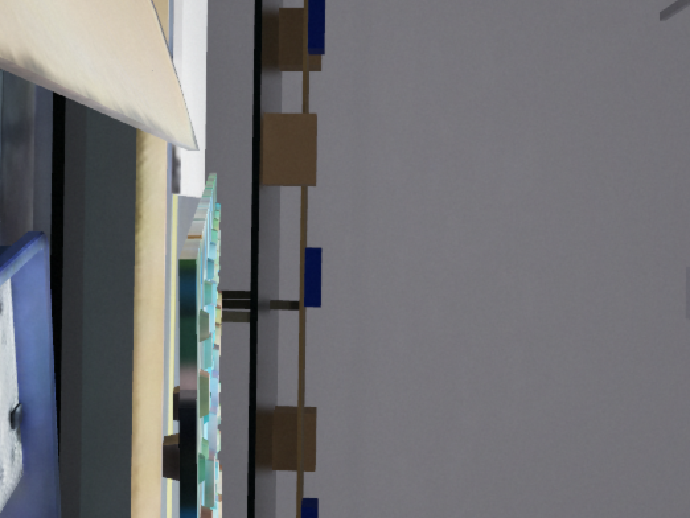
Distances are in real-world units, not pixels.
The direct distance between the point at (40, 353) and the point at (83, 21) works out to 61.2 centimetres.
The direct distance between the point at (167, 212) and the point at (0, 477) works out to 22.6 centimetres.
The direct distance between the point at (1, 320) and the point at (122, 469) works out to 73.8 centimetres.
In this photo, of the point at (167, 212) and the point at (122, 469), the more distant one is the point at (122, 469).
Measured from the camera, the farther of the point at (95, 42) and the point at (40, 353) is the point at (40, 353).
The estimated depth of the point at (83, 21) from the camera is 19.1 centimetres.
